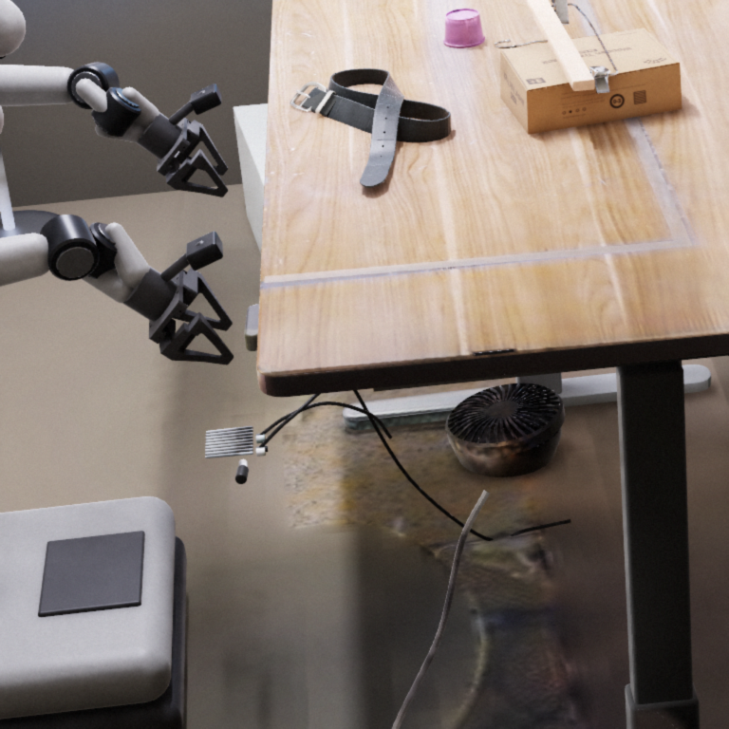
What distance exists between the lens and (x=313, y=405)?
125.60 inches

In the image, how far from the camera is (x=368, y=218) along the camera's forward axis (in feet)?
8.482

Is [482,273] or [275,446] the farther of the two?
[275,446]

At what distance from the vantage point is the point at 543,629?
3.305 meters

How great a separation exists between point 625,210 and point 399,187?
29.3 centimetres

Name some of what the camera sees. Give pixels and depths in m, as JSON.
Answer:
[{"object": "wooden bar", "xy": [576, 76], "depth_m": 2.708}, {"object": "floor fan", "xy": [504, 446], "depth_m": 3.662}, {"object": "black belt", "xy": [379, 109], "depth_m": 2.802}, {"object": "purple round container", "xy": [461, 21], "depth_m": 3.071}]

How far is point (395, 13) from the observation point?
3.250m

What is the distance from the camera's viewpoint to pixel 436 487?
3.708m

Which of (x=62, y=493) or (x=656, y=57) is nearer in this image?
(x=656, y=57)

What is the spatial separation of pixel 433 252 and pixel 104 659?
88.0 centimetres

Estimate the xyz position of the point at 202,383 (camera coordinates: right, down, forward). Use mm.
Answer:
(-309, 37, 4127)

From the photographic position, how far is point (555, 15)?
2.926 metres

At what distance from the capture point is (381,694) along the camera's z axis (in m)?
3.199

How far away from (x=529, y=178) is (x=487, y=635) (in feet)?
3.019

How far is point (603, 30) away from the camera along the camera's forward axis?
3.096 metres

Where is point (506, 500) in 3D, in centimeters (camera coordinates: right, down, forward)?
(23.9, 23.0, 364.8)

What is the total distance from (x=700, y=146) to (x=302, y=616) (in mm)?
1103

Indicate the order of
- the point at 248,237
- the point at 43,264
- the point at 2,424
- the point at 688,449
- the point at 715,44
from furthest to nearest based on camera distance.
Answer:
the point at 248,237 → the point at 2,424 → the point at 688,449 → the point at 715,44 → the point at 43,264
